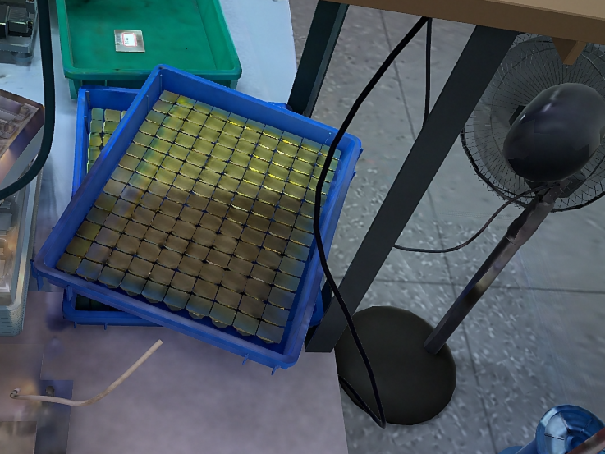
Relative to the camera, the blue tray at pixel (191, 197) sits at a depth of 106 cm.
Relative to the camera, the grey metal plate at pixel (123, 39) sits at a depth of 132 cm.
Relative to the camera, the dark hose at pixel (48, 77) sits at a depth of 71 cm.
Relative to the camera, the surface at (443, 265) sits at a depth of 216 cm.
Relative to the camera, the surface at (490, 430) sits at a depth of 186 cm.
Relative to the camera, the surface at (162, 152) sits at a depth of 111 cm.
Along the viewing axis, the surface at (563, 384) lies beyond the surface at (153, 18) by 62 cm.
